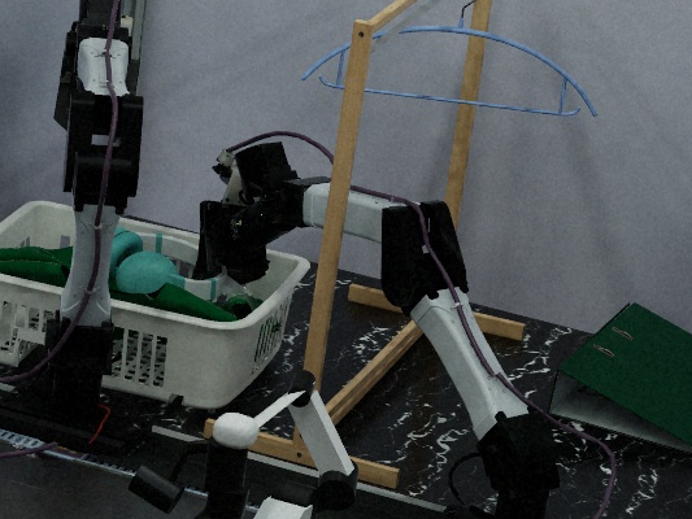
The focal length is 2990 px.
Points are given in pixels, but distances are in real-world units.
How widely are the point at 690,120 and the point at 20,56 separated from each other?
3.197ft

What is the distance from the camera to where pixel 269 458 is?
3924mm

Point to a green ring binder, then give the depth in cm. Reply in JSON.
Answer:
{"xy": [677, 400], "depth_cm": 418.8}

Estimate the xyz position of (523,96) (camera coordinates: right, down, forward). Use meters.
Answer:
(0.264, -0.241, 4.431)

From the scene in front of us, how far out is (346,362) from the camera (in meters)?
4.25

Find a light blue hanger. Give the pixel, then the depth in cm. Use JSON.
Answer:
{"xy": [545, 112], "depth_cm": 423.2}

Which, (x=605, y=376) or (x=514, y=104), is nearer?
(x=605, y=376)

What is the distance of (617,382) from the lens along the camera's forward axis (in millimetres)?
4171

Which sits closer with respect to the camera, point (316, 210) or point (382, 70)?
point (316, 210)

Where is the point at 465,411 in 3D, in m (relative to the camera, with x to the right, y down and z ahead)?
(0.165, 0.211, 4.143)

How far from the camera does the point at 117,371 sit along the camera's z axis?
160.89 inches

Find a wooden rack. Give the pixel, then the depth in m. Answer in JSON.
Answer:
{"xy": [312, 365], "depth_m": 3.864}

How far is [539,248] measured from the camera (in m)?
4.50

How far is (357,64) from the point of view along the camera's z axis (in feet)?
12.20

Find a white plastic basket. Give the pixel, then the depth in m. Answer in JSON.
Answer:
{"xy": [205, 349], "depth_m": 3.963}

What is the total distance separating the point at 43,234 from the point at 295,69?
50.6 cm

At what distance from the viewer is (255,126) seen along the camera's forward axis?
4591mm

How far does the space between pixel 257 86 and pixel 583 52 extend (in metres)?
0.52

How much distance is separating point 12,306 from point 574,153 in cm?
91.6

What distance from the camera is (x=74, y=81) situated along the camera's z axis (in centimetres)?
406.8

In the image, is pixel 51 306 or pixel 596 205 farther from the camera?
pixel 596 205
